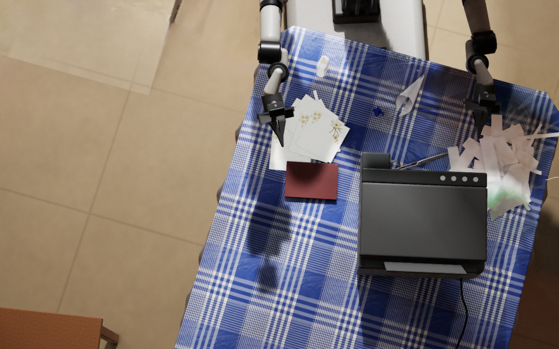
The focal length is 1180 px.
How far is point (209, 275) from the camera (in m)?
3.357
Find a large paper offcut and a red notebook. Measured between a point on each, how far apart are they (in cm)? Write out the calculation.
Large paper offcut: at (491, 175), depth ≈ 339.0 cm
Red notebook: at (300, 183), depth ≈ 339.7 cm
Gap in the image plane ≈ 54.8 cm
Depth gap = 339.7 - 339.0 = 0.7 cm
Total distance = √(gap in the image plane² + depth gap²) = √(54.8² + 0.7²) = 54.8 cm
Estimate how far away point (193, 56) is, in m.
4.270
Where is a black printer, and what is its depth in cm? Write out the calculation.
Position in the image: (433, 206)
Opposite edges: (358, 213), (486, 218)
Size in pixels = √((486 - 358)² + (218 - 213)²) = 128 px
True size ≈ 34.9 cm
Depth = focal length · true size / size in pixels = 1180 · 34.9 / 128 = 321.7 cm
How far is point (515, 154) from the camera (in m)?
3.408
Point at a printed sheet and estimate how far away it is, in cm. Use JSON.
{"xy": [305, 106], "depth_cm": 345.7}
